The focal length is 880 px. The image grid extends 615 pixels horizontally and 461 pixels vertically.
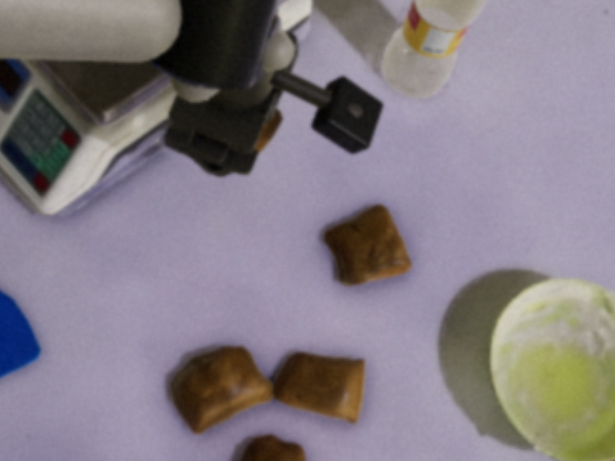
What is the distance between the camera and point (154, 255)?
0.810 meters

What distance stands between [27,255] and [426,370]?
1.217 feet

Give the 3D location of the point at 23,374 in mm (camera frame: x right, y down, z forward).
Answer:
(-237, 120, 762)

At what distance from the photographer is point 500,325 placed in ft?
2.532

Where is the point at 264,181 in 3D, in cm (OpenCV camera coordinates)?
(-4.1, -4.8, 84.8)

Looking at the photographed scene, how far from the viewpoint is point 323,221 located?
0.841 m

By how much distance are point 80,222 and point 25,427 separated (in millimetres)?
182

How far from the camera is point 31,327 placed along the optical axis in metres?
0.776

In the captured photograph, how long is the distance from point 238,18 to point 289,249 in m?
0.404

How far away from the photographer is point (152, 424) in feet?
2.494

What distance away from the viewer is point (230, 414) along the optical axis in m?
0.756

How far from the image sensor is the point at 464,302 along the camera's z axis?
2.718ft

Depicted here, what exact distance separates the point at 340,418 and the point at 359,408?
18mm

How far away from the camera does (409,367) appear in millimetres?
802
